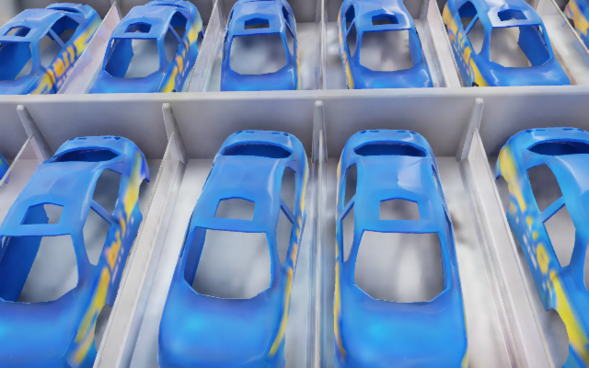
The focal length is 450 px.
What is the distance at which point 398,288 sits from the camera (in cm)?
20.1

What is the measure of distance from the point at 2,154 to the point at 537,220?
291 mm

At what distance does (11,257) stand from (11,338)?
46 millimetres

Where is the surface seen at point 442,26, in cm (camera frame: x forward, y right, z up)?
(30.1, 9.9, 10.6)

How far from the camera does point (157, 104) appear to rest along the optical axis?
0.24 m

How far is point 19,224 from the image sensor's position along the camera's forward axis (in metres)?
0.19

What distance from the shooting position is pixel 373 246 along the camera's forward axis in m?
0.22

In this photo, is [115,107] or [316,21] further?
[316,21]

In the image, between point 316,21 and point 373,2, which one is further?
point 316,21

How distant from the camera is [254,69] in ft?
1.04

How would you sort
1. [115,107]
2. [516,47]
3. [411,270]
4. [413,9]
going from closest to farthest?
[411,270], [115,107], [516,47], [413,9]

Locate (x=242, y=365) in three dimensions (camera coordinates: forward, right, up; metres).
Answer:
(0.163, -0.019, -0.066)

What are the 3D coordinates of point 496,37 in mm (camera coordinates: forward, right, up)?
(329, 149, 108)

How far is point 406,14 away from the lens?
0.28 meters

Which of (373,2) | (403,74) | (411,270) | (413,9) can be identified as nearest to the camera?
(411,270)

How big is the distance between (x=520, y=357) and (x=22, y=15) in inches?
14.05

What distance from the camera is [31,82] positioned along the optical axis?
283 mm

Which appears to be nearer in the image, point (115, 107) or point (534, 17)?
point (115, 107)

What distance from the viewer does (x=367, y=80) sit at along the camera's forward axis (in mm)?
267

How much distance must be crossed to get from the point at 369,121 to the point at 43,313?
0.17 metres

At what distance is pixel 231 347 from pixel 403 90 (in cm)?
14.9

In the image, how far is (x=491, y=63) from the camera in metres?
0.27

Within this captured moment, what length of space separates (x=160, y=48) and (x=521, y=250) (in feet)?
0.77
